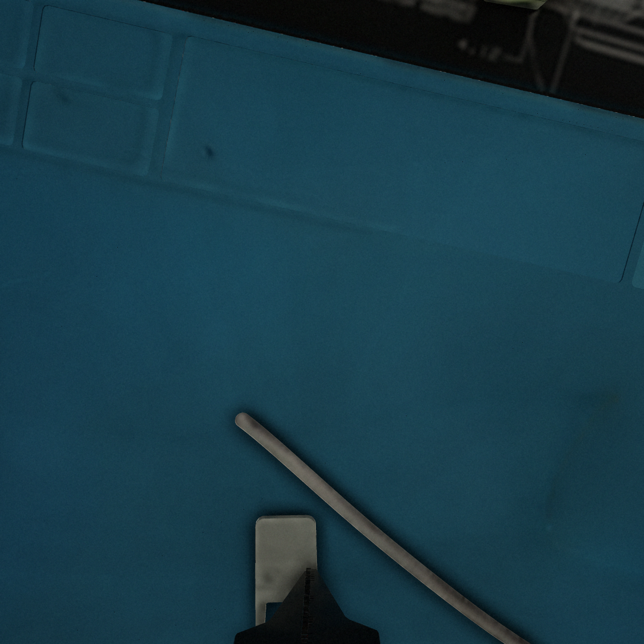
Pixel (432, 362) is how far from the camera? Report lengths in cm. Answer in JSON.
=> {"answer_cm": 14.4}
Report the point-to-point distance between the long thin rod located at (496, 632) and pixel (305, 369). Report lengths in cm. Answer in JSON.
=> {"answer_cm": 7.4}
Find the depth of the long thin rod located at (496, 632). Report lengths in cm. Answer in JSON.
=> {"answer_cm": 15.0}
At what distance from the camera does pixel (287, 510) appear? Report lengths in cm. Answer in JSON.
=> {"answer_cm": 14.9}
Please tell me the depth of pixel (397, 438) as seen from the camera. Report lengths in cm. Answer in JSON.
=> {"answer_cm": 14.7}
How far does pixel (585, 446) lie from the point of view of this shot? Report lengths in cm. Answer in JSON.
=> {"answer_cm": 14.7}
